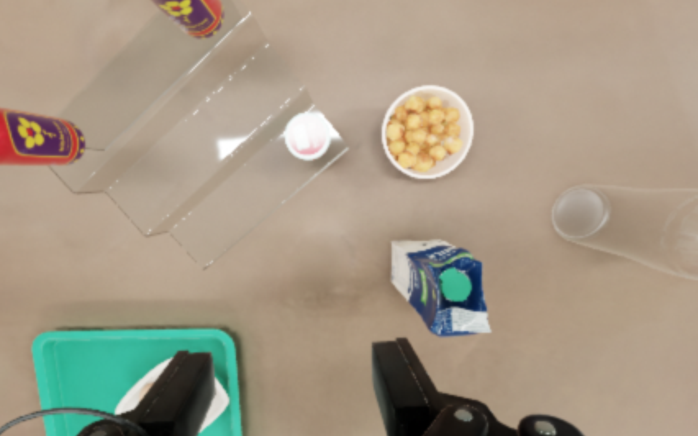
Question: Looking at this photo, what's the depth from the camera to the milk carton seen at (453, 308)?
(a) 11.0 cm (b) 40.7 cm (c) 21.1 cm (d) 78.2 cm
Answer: b

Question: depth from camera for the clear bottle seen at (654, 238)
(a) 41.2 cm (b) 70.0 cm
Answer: a

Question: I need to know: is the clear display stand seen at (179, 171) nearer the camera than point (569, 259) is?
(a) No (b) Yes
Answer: b

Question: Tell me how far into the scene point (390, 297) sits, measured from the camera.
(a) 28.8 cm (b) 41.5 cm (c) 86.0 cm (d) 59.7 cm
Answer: d

